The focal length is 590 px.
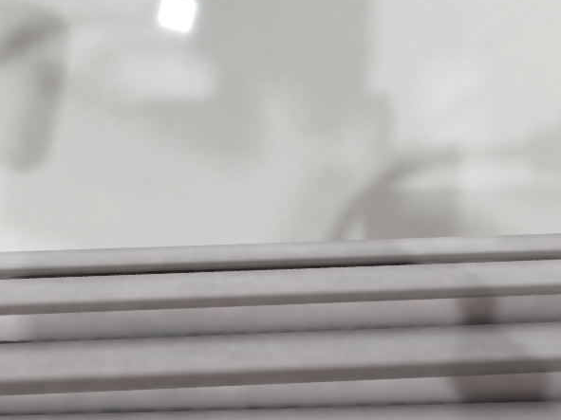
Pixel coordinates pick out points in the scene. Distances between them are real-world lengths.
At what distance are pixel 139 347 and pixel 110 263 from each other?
2.2cm

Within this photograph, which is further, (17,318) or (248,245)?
(248,245)

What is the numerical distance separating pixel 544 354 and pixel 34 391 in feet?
0.14

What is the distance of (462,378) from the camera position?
0.05m

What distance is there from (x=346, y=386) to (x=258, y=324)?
0.035 feet

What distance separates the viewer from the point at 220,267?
7.0cm

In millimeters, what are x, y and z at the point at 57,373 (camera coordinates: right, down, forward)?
(-18, 13, 48)

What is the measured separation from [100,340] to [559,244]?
0.06m

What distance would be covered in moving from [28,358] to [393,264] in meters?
0.04

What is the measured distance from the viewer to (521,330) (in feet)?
0.18

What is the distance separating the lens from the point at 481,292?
56 millimetres

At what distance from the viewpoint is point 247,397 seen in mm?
47

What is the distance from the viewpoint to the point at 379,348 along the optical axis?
0.168 ft

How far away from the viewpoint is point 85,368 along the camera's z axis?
0.05 m

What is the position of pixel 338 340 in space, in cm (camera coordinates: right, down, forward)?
(0.5, 1.2, 5.3)

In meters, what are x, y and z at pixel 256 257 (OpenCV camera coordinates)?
(-0.003, 0.006, 0.073)

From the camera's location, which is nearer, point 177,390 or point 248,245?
point 177,390

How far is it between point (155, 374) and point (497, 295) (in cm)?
3.2

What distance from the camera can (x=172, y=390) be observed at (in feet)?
0.15

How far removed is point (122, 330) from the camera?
2.10 inches
